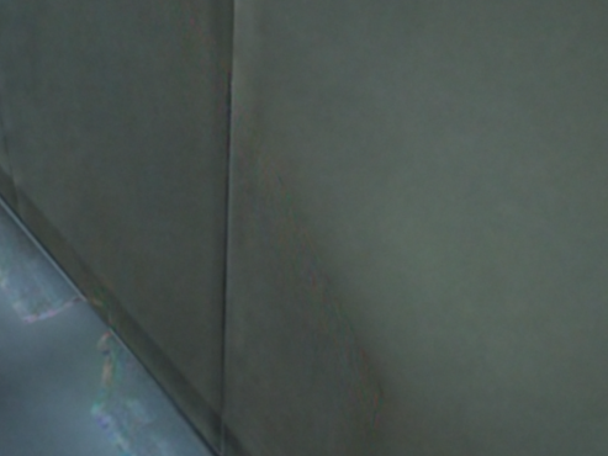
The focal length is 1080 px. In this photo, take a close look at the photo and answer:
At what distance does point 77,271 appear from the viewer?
1.243m

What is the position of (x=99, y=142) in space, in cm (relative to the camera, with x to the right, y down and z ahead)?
(-18.3, -7.6, 100.4)

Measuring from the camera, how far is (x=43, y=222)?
125.5 cm

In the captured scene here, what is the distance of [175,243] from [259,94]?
274mm

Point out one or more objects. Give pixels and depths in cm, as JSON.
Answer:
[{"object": "grey-green vertical panel", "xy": [109, 73], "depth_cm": 91.5}]

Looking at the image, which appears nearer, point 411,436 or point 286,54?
point 286,54

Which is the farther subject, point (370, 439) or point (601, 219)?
point (370, 439)

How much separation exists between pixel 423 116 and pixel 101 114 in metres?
0.445

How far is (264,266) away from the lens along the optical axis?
847 mm

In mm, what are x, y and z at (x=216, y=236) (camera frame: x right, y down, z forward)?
(-70, 7, 893)

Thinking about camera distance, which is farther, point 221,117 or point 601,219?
point 221,117

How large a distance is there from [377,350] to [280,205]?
0.125 m

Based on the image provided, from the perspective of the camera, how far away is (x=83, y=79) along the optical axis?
0.965 metres

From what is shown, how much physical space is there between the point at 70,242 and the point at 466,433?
0.625 meters

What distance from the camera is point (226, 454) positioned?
1.129 m

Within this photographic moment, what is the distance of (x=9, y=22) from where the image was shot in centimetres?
104.5

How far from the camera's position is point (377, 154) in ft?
2.129

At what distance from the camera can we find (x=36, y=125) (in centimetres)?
111.9
